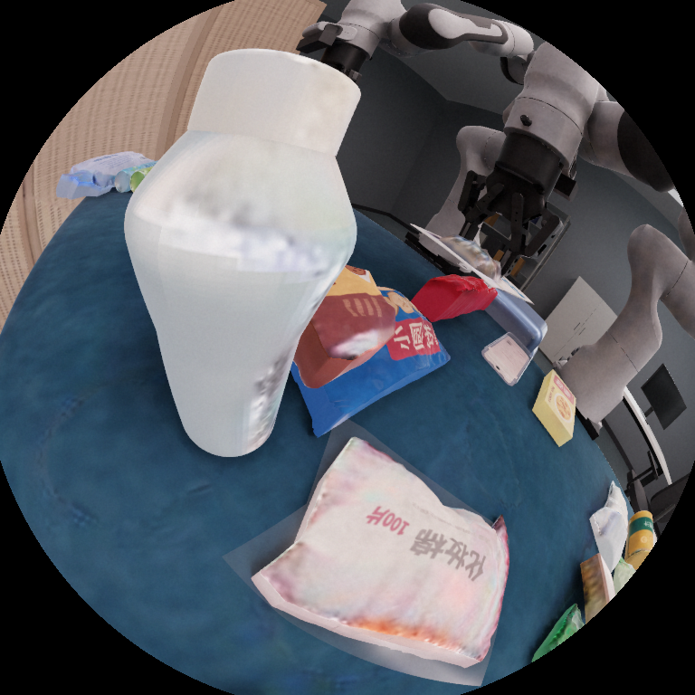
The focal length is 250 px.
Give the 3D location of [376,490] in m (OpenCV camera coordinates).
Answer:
(0.015, 0.076, 0.118)

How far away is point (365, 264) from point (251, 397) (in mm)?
328

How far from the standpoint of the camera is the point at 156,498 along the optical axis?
0.279 ft

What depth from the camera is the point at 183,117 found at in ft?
1.81

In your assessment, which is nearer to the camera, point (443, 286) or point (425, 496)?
point (425, 496)

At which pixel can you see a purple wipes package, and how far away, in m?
(136, 159), 0.319 m

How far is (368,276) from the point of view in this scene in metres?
0.17

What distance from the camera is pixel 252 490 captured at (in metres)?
0.11

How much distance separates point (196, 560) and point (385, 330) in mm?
160

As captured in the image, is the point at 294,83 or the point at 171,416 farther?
the point at 171,416

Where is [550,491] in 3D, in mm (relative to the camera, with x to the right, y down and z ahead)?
(221, 157, 178)

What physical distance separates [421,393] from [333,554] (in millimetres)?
154

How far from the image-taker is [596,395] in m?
0.29

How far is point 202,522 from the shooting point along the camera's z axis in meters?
0.09

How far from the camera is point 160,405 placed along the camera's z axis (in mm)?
120

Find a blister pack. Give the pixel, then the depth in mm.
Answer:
[476,256], 228 mm

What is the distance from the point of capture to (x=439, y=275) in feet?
1.61

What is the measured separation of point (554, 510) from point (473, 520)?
156 millimetres

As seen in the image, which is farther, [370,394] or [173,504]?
[370,394]

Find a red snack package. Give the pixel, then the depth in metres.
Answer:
(447, 297), 0.305 metres

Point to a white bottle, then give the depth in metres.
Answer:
(258, 247), 0.040 metres
